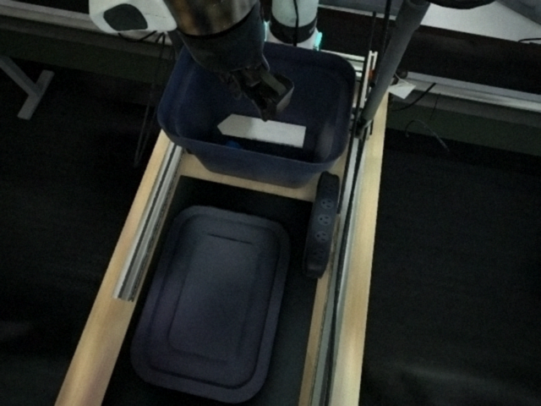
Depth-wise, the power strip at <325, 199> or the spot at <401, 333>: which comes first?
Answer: The power strip at <325, 199>
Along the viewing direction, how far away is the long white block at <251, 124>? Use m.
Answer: 0.88 m
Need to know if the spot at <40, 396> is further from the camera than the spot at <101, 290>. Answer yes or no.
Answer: Yes
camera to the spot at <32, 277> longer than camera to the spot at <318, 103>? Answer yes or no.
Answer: Yes
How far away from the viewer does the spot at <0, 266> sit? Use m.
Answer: 1.47 m
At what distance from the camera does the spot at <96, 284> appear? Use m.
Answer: 1.45 m
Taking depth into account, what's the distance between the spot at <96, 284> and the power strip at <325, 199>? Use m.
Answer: 1.21 m
